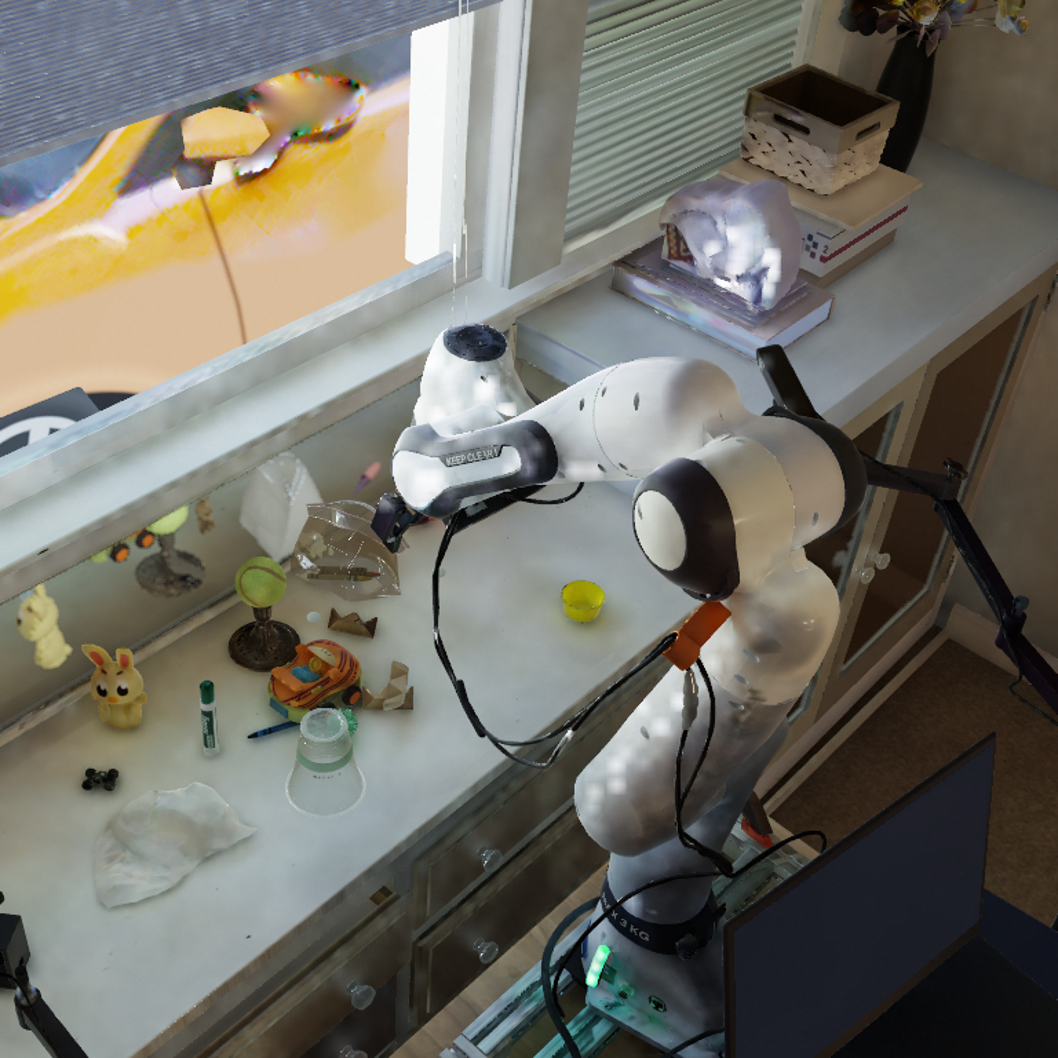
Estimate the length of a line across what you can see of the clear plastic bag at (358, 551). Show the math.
Actual span ~ 14.3 cm
Endpoints: (299, 537), (398, 561)
Apparent span = sqrt((398 - 299)**2 + (561 - 537)**2) = 102 px
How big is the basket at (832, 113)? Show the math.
Actual span ~ 24.1 cm
Endpoints: (744, 100), (880, 156)
Apparent span = sqrt((880 - 744)**2 + (156 - 100)**2) = 147 px
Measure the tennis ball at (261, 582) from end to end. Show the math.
Actual span ~ 6.4 cm
Endpoints: (261, 556), (261, 607)
Apparent span = 607 - 556 = 51 px
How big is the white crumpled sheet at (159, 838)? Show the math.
Actual span ~ 16.2 cm
Endpoints: (96, 881), (221, 797)
Apparent span = sqrt((221 - 96)**2 + (881 - 797)**2) = 151 px
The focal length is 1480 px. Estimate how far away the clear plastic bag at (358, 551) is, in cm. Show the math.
Depth = focal length * actual span / apparent span = 1480 * 14.3 / 102 = 207.5 cm
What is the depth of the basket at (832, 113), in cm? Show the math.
Depth = focal length * actual span / apparent span = 1480 * 24.1 / 147 = 242.6 cm
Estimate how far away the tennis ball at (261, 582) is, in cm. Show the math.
Depth = focal length * actual span / apparent span = 1480 * 6.4 / 51 = 185.7 cm
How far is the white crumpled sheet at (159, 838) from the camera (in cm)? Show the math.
Depth = focal length * actual span / apparent span = 1480 * 16.2 / 151 = 158.8 cm
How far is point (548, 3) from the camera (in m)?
1.891
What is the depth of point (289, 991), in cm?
167.7
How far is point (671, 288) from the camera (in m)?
2.216
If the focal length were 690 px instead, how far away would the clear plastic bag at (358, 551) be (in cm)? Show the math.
Depth = focal length * actual span / apparent span = 690 * 14.3 / 102 = 96.7 cm
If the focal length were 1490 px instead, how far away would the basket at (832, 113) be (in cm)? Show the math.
Depth = focal length * actual span / apparent span = 1490 * 24.1 / 147 = 244.3 cm
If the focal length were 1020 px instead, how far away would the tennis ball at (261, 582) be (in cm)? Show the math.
Depth = focal length * actual span / apparent span = 1020 * 6.4 / 51 = 128.0 cm
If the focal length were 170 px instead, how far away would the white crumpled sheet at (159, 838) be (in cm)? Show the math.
Depth = focal length * actual span / apparent span = 170 * 16.2 / 151 = 18.2 cm
